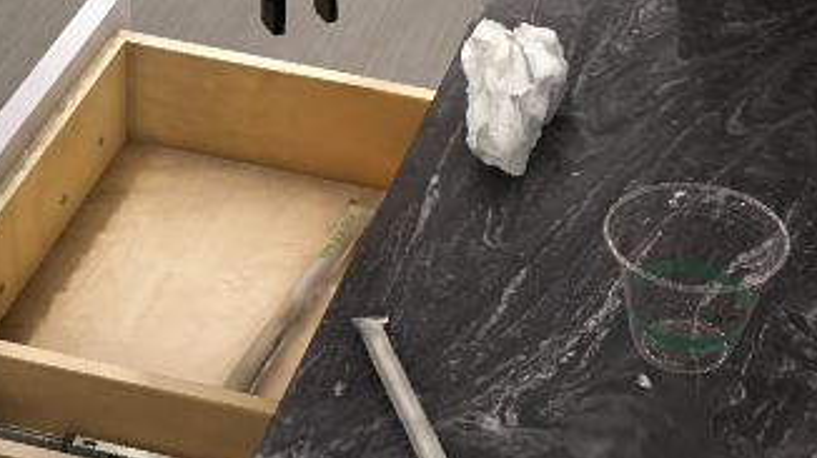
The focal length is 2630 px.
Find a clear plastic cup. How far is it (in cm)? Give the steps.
Location: (710, 266)
Edge pixels: (635, 342), (724, 188)
Apparent size = √((724 − 635)² + (342 − 188)²) = 178 px
True size ≈ 9.7 cm
Depth = focal length × true size / apparent size = 2630 × 9.7 / 178 = 143.3 cm
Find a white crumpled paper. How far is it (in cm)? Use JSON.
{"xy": [502, 63], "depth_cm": 158.7}
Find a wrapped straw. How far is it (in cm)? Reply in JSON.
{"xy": [347, 229], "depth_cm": 174.0}
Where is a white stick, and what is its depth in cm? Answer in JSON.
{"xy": [389, 371], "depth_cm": 137.6}
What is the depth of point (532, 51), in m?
1.594
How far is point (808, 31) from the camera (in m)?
1.730
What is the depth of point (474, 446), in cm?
134.7
